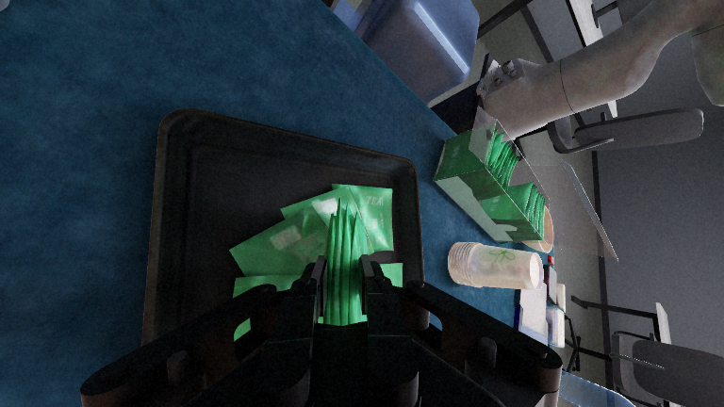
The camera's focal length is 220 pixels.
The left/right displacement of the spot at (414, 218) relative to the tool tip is 10 centimetres to the right.
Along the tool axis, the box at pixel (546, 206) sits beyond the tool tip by 16 centimetres.
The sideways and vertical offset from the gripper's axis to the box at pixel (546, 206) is 29 centimetres to the right and 2 centimetres up.
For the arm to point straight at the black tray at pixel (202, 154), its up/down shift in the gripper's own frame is 8 centimetres up.
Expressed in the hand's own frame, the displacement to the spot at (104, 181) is 18 centimetres to the left, 6 centimetres up and 4 centimetres forward.
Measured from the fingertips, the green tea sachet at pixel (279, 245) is 10 centimetres away.
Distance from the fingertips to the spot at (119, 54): 25 centimetres.
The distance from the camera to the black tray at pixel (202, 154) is 20 centimetres.
